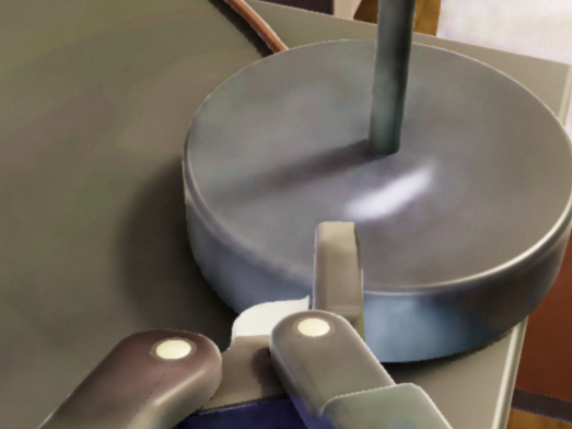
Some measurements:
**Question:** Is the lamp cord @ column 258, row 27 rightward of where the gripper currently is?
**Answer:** no

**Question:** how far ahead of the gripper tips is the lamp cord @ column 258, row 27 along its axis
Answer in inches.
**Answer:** 8.1

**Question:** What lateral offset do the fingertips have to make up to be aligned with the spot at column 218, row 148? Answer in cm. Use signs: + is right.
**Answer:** -5.9

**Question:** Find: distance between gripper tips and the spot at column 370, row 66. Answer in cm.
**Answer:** 14.1

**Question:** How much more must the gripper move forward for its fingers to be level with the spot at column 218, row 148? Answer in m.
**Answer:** 0.099

